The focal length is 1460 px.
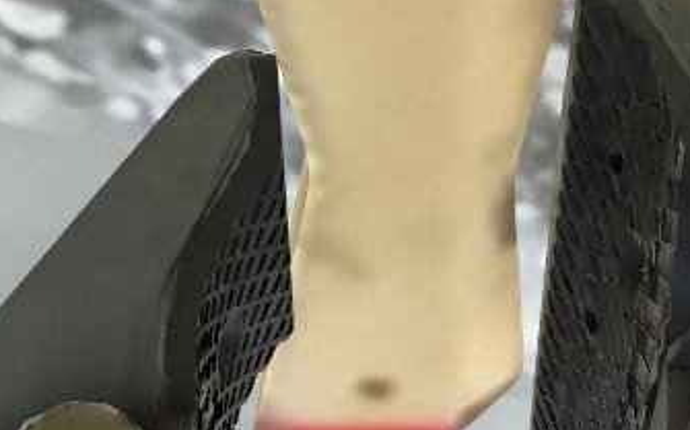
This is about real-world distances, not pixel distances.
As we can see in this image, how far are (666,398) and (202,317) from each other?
33 mm

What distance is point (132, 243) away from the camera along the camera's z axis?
10.4 cm

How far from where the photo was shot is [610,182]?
0.10 meters

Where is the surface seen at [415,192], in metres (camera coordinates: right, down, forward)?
(0.006, -0.002, 0.123)

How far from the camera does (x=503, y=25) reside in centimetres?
10.9

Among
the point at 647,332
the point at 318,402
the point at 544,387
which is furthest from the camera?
the point at 318,402

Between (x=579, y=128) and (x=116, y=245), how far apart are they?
0.03 meters

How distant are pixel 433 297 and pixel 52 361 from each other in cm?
4.6

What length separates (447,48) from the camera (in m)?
0.11

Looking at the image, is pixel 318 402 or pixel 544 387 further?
pixel 318 402

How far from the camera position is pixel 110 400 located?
96 millimetres

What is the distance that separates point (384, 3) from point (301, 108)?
0.01 m

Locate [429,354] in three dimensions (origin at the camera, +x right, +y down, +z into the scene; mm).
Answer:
(8, 14, 143)

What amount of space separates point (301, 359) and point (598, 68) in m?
0.06

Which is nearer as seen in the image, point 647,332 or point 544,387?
point 647,332

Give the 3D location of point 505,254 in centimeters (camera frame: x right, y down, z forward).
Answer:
(1.5, 0.4, 13.2)

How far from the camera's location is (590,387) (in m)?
0.12

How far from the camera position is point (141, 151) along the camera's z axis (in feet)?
0.36

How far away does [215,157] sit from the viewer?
0.11m

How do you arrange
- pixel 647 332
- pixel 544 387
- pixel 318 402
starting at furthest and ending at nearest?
pixel 318 402 → pixel 544 387 → pixel 647 332

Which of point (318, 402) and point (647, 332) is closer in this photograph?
point (647, 332)

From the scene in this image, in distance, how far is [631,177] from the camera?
3.83 inches
